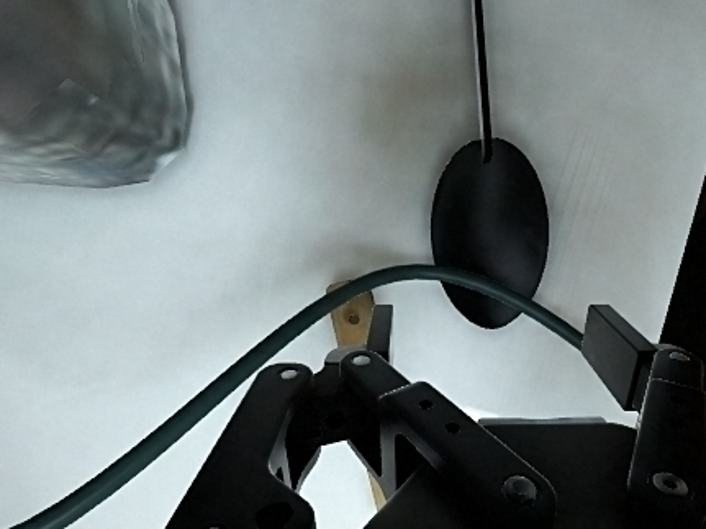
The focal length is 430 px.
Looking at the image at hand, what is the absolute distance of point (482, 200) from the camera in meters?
0.24

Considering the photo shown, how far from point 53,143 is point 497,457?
215 mm

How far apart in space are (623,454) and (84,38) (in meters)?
0.23

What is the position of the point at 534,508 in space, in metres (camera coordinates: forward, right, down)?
(0.060, 0.029, 0.038)

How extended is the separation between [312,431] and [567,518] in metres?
0.07

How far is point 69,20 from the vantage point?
0.602 ft

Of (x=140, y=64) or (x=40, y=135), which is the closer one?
(x=40, y=135)

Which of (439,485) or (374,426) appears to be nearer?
(439,485)

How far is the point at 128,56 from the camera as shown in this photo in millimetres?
215

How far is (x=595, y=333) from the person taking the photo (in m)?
0.14

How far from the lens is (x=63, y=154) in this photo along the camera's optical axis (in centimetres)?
21.6

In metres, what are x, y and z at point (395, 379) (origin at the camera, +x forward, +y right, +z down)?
(0.104, 0.012, 0.029)

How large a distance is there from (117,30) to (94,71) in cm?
2.8

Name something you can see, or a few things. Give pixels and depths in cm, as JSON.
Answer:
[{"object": "black spoon", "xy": [484, 200], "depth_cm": 23.6}]

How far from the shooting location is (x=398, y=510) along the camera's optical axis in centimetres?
7.1

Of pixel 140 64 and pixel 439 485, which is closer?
pixel 439 485

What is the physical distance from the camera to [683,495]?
0.06 metres

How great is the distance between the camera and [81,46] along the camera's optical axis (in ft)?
0.62
